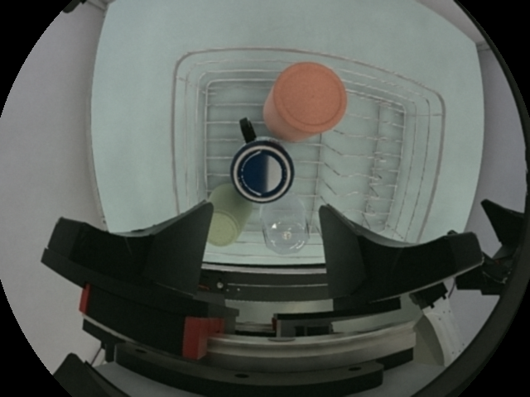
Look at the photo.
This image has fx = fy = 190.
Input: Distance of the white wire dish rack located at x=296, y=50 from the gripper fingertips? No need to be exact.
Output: About 18 centimetres
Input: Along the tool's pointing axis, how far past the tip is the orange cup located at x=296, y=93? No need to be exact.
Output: About 7 centimetres
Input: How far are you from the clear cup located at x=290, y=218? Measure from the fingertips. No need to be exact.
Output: About 12 centimetres
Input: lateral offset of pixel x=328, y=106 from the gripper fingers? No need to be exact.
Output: 5 centimetres right
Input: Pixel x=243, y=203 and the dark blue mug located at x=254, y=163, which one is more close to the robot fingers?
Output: The dark blue mug located at x=254, y=163
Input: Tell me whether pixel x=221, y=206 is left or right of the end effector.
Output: Left
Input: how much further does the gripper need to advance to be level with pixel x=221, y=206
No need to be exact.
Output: About 5 centimetres
